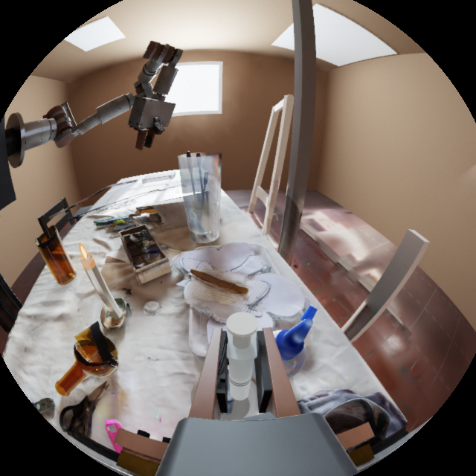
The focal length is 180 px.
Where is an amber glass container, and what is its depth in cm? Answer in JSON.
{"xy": [65, 267], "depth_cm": 32.2}
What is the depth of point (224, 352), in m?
0.068
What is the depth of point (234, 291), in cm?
33.9
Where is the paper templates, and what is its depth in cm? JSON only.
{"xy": [264, 287], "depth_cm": 35.3}
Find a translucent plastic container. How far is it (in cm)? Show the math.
Location: (204, 196)
Opposite edges: (182, 197), (220, 197)
Size in pixels = 220 - 182 = 38 px
Physical size ≈ 10.1 cm
Distance = focal length × physical size / size in pixels = 180 × 10.1 / 38 = 47.8 cm
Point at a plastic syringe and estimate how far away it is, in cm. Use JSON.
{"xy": [237, 355], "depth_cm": 7.5}
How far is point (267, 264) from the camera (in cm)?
41.8
